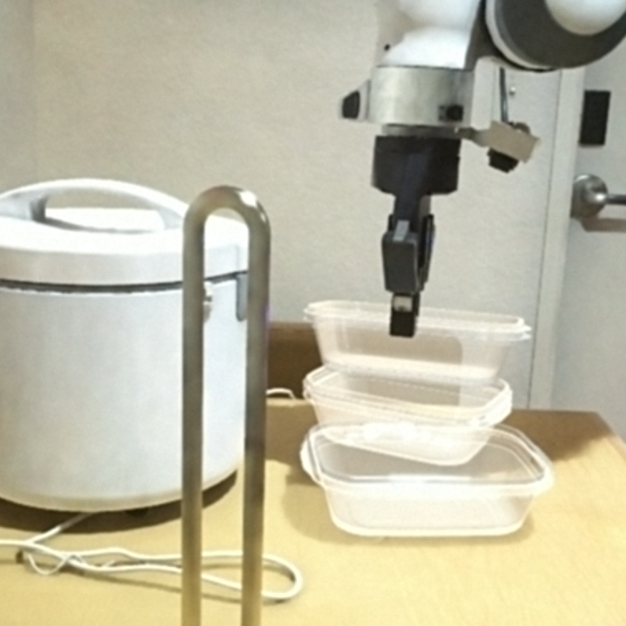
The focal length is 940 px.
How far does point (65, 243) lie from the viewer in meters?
0.713

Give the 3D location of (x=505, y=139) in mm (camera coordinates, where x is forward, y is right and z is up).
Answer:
(733, 150, 135)

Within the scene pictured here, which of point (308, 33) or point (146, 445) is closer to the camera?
point (146, 445)

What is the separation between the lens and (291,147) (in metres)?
1.833

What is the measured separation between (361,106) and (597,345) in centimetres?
139.0

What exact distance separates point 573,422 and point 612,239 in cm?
101.4

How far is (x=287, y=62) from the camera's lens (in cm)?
179.8

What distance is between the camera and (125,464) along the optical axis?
74.7 centimetres

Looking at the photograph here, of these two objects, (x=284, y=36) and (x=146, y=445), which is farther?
(x=284, y=36)

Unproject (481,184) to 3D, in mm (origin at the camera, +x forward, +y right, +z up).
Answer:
(1837, 328, 250)

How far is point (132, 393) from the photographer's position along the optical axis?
736mm

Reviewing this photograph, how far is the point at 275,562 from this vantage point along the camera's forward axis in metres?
0.714

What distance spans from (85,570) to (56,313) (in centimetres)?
19.4

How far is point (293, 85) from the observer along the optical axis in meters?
1.807

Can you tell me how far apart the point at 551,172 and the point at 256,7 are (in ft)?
2.119

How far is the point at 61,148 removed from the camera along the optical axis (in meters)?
1.847
